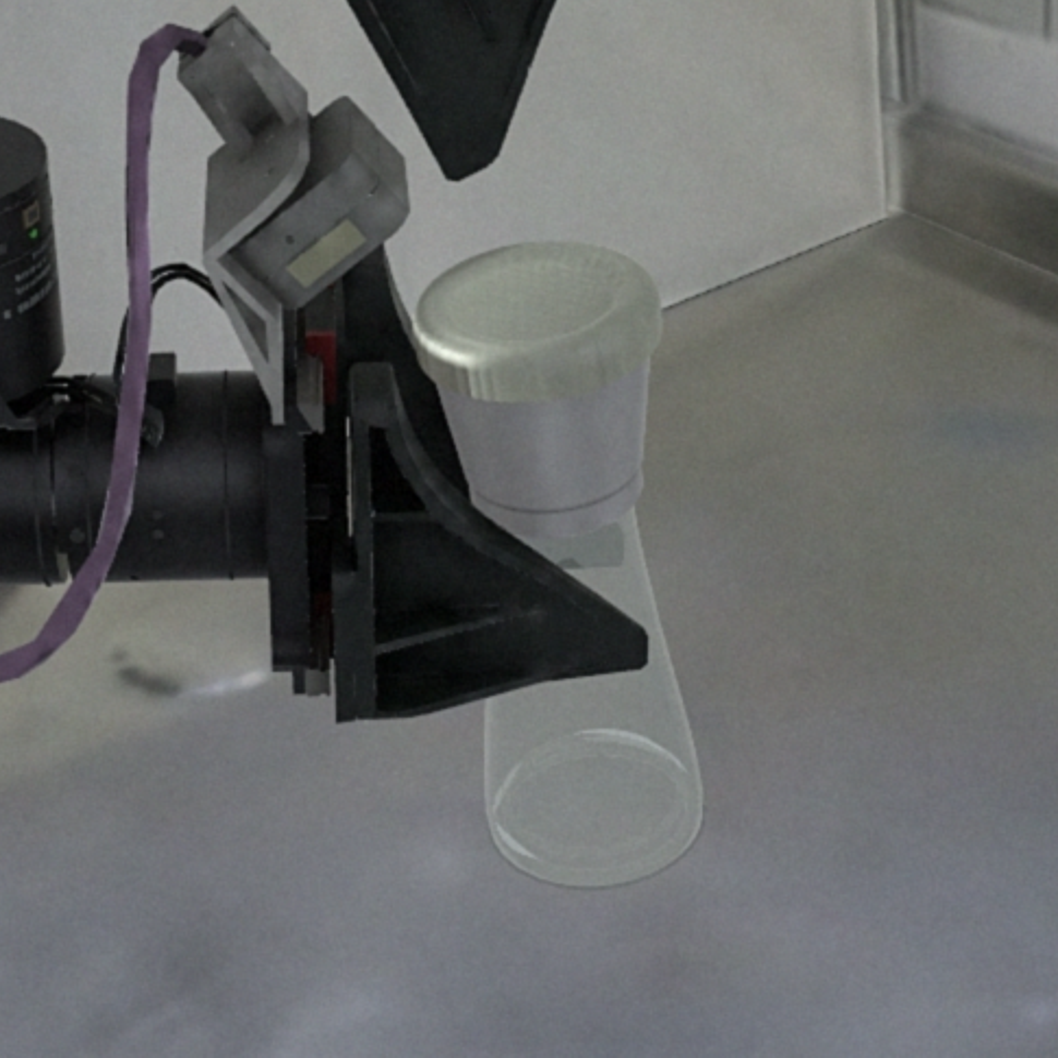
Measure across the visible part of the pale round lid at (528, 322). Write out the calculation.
Actual size ≈ 6.4 cm
Edges: (412, 334), (660, 309)
Apparent size = sqrt((660 - 412)^2 + (334 - 309)^2) = 249 px
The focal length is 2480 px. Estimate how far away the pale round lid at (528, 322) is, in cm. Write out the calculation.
Depth = focal length * actual size / apparent size = 2480 * 6.4 / 249 = 63.7 cm
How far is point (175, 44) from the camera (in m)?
0.615
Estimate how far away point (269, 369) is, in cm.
62.1
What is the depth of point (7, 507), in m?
0.653
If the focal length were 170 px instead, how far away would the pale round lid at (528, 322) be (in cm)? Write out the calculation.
Depth = focal length * actual size / apparent size = 170 * 6.4 / 249 = 4.4 cm
